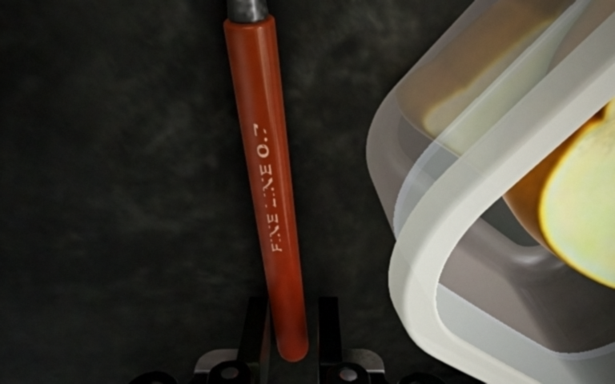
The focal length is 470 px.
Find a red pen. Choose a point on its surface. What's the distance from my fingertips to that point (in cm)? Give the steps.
Where the fingertips would meet: pixel (293, 322), depth ≈ 17.3 cm
Red pen: pixel (282, 274), depth ≈ 14.9 cm
Ahead = object depth − fingertip depth = 14.9 − 17.3 = -2.4 cm
Right of the fingertips ≈ -0.3 cm
Down from the fingertips ≈ -2.2 cm
Distance = √(ahead² + right² + down²) = √((-2.4)² + (-0.3)² + (-2.2)²) = 3.3 cm
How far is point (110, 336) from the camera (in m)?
0.166
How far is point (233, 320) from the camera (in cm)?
17.5
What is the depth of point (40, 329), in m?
0.158
